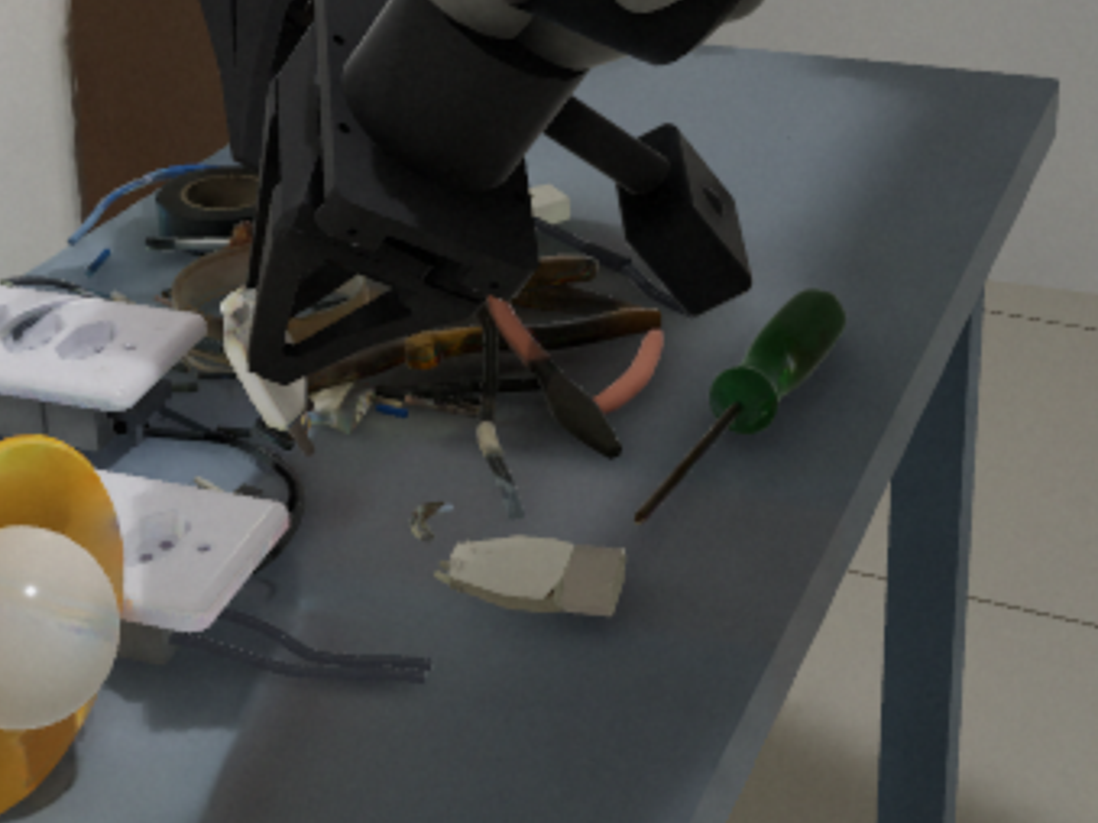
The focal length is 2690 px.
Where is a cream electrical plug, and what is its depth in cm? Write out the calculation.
Position in the image: (500, 565)
Endpoints: (450, 565), (623, 583)
Span in the image = √((623 − 450)² + (583 − 565)²) = 174 px
True span ≈ 6.1 cm
Depth = focal length × true span / span in the image = 2690 × 6.1 / 174 = 94.3 cm
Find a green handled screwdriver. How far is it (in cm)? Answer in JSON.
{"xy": [756, 400], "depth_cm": 101.3}
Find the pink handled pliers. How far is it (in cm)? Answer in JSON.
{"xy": [584, 409], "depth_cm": 102.9}
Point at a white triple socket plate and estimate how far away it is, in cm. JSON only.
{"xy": [17, 335], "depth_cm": 105.5}
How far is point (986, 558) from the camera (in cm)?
231.2
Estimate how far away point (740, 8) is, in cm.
70.0
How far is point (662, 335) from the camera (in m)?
1.095
